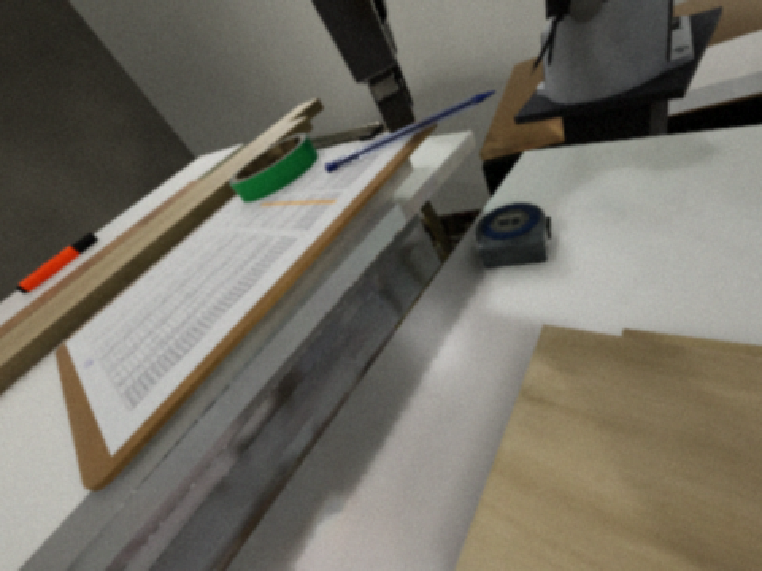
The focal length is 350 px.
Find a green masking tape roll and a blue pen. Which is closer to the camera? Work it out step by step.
Green masking tape roll: at (277, 175), depth ~ 33.5 cm
Blue pen: at (454, 108), depth ~ 26.8 cm
Compare the depths: 26.8 < 33.5
Closer: blue pen
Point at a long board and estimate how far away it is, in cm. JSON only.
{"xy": [227, 400], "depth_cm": 20.1}
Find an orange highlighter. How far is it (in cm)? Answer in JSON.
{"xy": [72, 251], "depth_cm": 51.8}
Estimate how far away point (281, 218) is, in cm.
28.7
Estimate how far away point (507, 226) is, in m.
0.341
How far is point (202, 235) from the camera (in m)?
0.353
